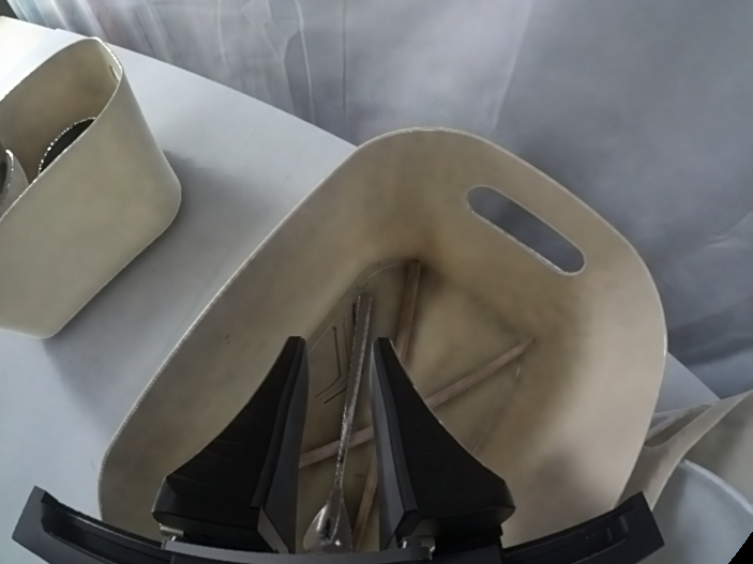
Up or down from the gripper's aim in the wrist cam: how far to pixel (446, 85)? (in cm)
up: 9.1 cm
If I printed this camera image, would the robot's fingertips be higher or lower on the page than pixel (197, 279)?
lower
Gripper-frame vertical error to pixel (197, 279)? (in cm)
down: 6.0 cm
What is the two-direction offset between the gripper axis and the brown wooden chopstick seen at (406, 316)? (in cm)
right: 4.8 cm and down: 6.6 cm
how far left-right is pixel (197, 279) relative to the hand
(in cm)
left: 11.9 cm
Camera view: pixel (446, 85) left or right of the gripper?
right
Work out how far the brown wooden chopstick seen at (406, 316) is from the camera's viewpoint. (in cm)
roughly 24.0 cm
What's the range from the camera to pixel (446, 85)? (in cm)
roughly 26.3 cm
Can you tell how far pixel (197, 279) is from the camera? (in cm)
roughly 26.9 cm
